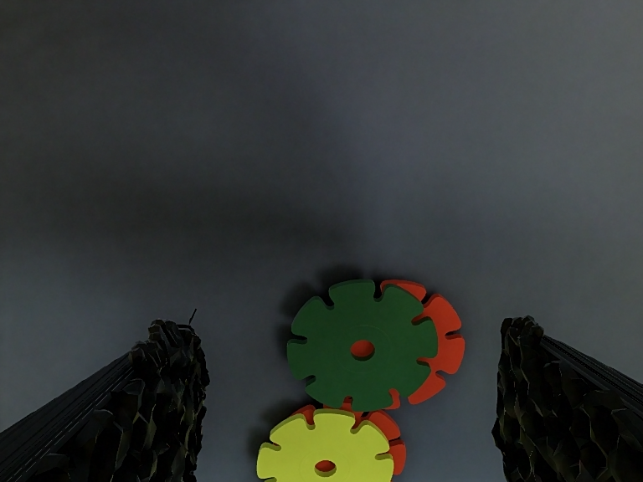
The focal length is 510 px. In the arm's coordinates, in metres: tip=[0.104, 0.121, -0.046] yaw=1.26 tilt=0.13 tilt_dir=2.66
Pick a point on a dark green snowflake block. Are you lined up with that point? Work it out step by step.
Dark green snowflake block: pixel (332, 326)
Going straight down, the gripper lands at: (335, 266)
Gap right in the image ≈ -0.001 m
Gap up in the image ≈ -0.012 m
Image right, in the arm's axes = (cos(yaw), sin(yaw)) = (cos(1.26), sin(1.26)) = (0.306, 0.952)
Image up, in the arm's axes = (-sin(yaw), cos(yaw)) = (-0.952, 0.306)
Move = gap right × image right + gap up × image up = -0.001 × (0.306, 0.952) + (-0.012) × (-0.952, 0.306) = (0.011, -0.005) m
Target = tip + move = (0.104, 0.121) + (0.011, -0.005) = (0.115, 0.116) m
Length of the move = √(0.011² + (-0.005)²) = 0.012 m
Lined up (within 0.02 m)? 0.012 < 0.02, so yes
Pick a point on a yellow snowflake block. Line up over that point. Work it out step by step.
Yellow snowflake block: pixel (340, 443)
Going straight down, the gripper lands at: (335, 266)
Gap right in the image ≈ 0.000 m
Gap up in the image ≈ -0.044 m
Image right, in the arm's axes = (cos(yaw), sin(yaw)) = (cos(1.26), sin(1.26)) = (0.306, 0.952)
Image up, in the arm's axes = (-sin(yaw), cos(yaw)) = (-0.952, 0.306)
Move = gap right × image right + gap up × image up = 0.000 × (0.306, 0.952) + (-0.044) × (-0.952, 0.306) = (0.042, -0.013) m
Target = tip + move = (0.104, 0.121) + (0.042, -0.013) = (0.146, 0.108) m
Length of the move = √(0.042² + (-0.013)²) = 0.044 m
Lined up already (within 0.02 m)? 0.044 ≥ 0.02, so no
